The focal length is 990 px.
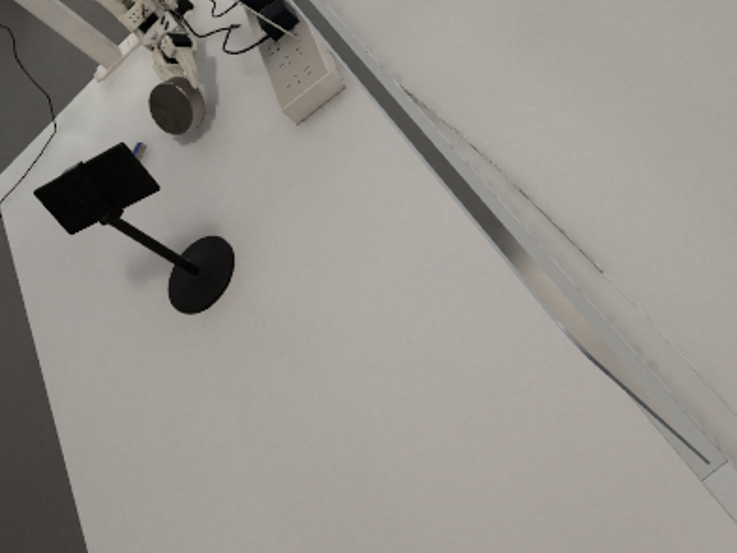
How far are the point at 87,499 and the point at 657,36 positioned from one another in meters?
0.852

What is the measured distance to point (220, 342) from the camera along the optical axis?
3.949ft

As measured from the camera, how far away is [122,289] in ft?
4.457

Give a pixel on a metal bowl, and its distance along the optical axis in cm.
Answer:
(180, 100), 135.8 cm

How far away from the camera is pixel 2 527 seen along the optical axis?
248.0 centimetres

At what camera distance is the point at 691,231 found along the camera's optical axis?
0.916 m

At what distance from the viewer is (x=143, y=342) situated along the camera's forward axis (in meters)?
1.286

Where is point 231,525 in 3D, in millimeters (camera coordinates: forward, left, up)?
(1073, 148, -268)

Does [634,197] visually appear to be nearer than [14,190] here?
Yes

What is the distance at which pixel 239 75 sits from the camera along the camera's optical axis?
1417 mm

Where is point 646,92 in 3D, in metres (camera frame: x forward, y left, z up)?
(1.007, -0.279, 0.186)

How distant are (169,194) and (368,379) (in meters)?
0.495

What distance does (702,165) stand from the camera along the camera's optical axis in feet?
3.075

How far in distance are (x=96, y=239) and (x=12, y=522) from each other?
1.317 m

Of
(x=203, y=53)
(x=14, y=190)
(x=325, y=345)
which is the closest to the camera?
(x=325, y=345)

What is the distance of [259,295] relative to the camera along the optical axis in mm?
1199

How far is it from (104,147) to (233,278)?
0.445 meters

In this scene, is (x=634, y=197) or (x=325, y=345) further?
(x=325, y=345)
